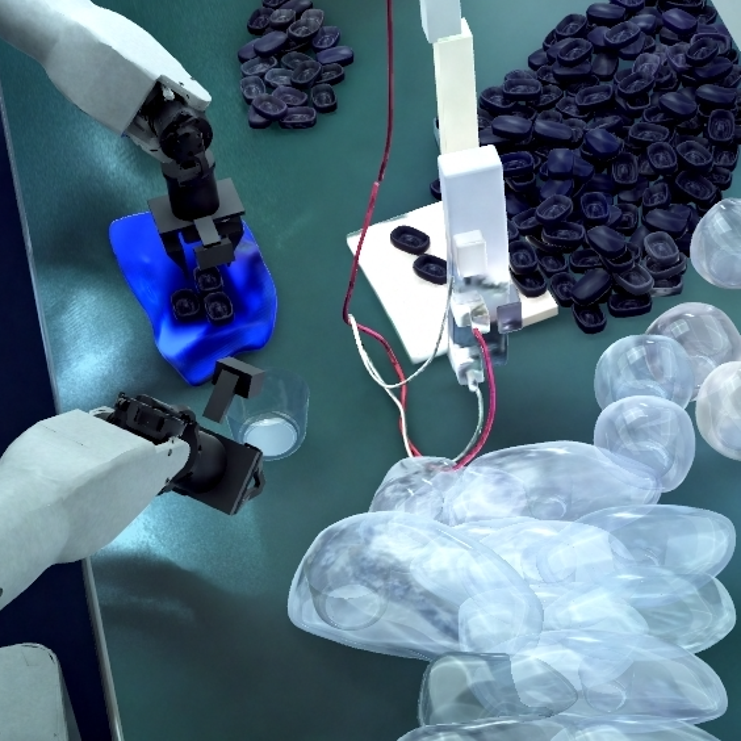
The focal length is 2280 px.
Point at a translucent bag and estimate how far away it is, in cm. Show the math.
Position in the image: (480, 603)
Edges: (299, 565), (543, 610)
Apparent size = √((543 - 299)² + (610 - 565)²) = 248 px
Actual size ≈ 25.7 cm
Distance = focal length · actual size / apparent size = 2280 · 25.7 / 248 = 236.3 cm
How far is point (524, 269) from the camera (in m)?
2.63
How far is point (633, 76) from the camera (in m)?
2.84
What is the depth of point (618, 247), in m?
2.59
